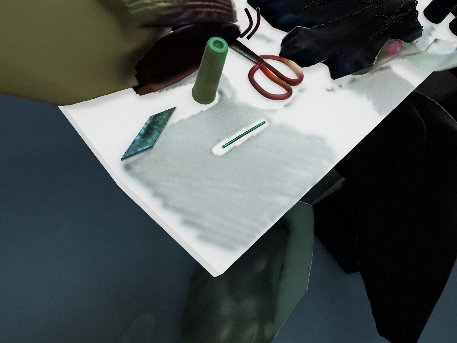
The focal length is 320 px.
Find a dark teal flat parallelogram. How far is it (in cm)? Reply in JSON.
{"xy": [150, 128], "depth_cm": 49.3}
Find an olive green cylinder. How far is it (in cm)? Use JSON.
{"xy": [212, 75], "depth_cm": 48.8}
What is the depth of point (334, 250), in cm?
127.8
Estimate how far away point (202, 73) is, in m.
0.491
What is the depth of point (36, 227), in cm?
108.2
